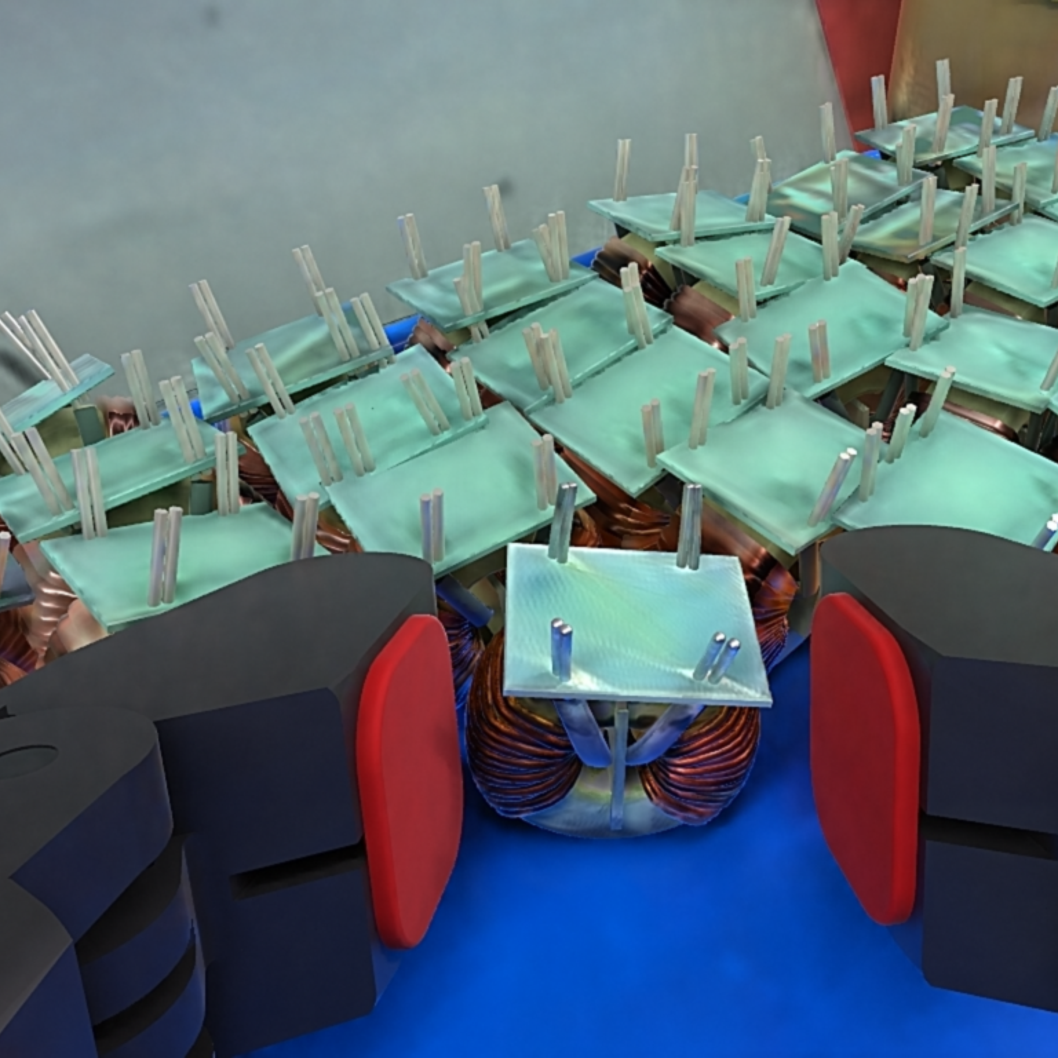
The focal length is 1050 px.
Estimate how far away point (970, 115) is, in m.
0.273
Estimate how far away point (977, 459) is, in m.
0.165
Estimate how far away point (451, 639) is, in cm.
16.6
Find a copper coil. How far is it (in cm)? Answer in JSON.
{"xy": [660, 671], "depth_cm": 13.7}
